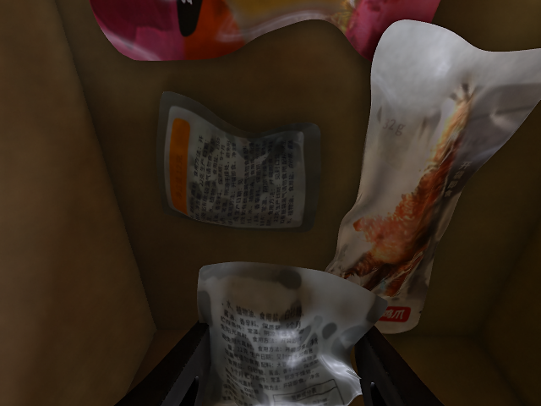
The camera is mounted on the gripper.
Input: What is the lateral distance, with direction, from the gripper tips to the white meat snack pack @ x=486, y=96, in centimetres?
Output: Right: 7.1 cm.
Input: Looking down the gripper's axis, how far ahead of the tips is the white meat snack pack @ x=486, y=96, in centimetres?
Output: 3.6 cm.
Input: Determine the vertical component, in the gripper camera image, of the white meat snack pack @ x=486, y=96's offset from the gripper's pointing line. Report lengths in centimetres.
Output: Up: 8.3 cm.
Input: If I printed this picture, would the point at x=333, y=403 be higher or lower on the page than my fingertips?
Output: Lower.
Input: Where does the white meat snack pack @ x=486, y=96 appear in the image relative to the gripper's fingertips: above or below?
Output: Above.
